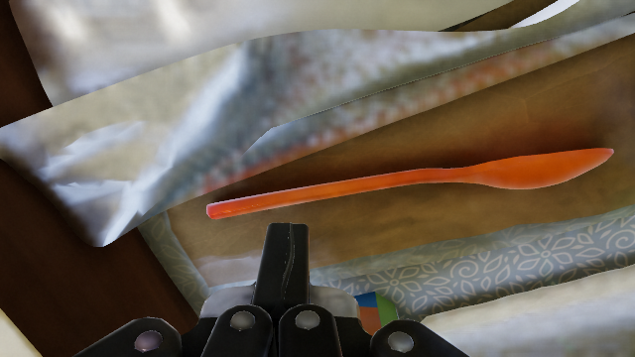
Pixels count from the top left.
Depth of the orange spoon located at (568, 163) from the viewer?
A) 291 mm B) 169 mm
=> B)
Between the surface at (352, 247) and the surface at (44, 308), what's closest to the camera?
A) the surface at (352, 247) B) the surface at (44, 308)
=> B)
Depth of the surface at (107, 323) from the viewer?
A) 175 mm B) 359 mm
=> A)
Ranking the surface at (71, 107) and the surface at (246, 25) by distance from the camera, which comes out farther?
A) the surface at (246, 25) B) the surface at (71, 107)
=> A)
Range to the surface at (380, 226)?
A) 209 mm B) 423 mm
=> A)
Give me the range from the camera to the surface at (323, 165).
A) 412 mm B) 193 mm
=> B)
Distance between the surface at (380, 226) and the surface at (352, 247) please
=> 16 mm
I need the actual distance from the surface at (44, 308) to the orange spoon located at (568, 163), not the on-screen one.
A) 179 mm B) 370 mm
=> A)
